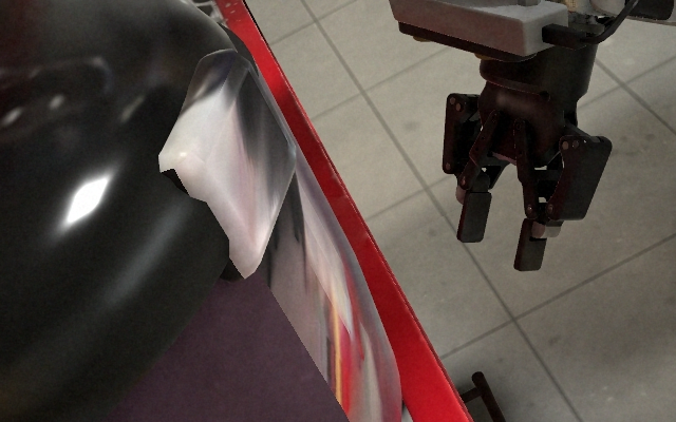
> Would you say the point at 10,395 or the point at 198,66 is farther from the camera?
point at 198,66
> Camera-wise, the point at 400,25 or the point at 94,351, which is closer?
point at 94,351
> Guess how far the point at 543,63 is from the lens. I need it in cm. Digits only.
72.5
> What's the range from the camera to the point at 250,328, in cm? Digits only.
37.5
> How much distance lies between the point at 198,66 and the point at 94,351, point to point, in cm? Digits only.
10.9
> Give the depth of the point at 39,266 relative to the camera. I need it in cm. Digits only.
30.9
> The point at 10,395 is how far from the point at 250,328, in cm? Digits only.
9.6
